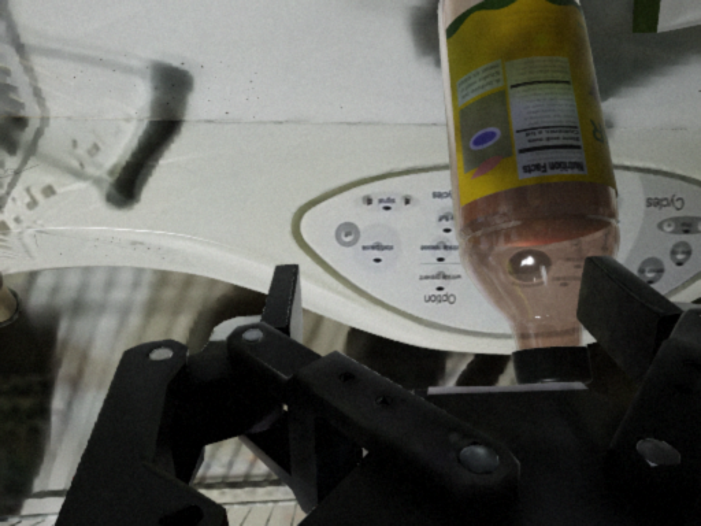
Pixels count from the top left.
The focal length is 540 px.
What's the range from the camera to the point at (319, 166)? Answer: Around 15.1 in.
What's the range from the camera to the point at (633, 65)? Answer: Around 12.9 in.
What's the range from the camera to the point at (295, 85)? Answer: Around 13.2 in.
What's the range from the camera to the point at (371, 62)? Answer: Around 12.4 in.
What's the range from the camera to the point at (173, 444)? Answer: Around 4.4 in.
What's the range from the camera to the point at (144, 202)? Answer: Around 14.7 in.
How far would I have to move to get from the point at (295, 85) to the point at (144, 202) in a straight line? Answer: Around 5.3 in.
